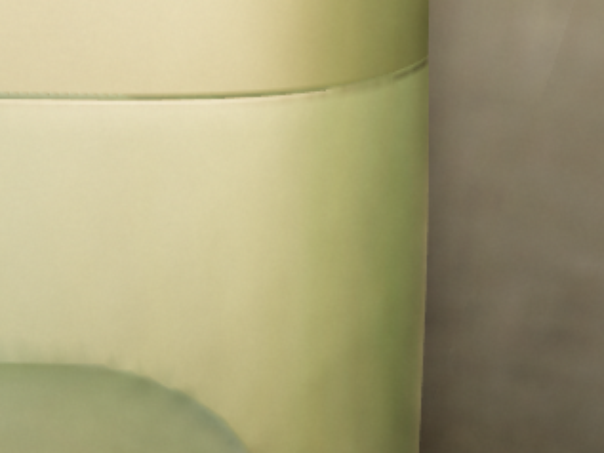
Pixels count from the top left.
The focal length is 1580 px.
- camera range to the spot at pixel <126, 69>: 8.2 centimeters
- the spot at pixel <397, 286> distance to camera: 9.2 centimeters
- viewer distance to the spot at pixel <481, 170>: 9.3 centimeters
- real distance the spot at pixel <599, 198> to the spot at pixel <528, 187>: 0.4 centimeters
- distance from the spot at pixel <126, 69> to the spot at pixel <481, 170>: 2.3 centimeters
